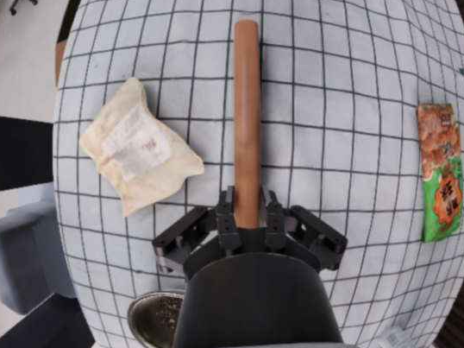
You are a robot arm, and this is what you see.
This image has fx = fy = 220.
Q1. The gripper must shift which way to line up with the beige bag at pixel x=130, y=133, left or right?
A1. Left

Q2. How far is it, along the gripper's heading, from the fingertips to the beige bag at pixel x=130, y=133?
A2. 1.0 centimetres

